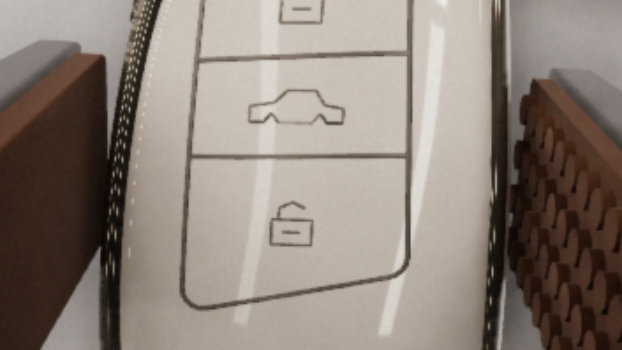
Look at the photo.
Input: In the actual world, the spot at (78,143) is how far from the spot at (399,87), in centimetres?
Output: 3.0 cm
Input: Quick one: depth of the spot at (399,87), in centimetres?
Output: 8.9 cm
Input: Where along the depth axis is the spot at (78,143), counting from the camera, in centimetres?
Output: 8.8 cm
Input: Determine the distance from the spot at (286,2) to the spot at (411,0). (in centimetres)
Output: 1.2 cm
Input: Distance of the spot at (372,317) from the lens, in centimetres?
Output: 9.1 cm
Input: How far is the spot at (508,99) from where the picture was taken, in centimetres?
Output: 9.4 cm
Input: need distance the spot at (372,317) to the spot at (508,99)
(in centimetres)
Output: 2.5 cm
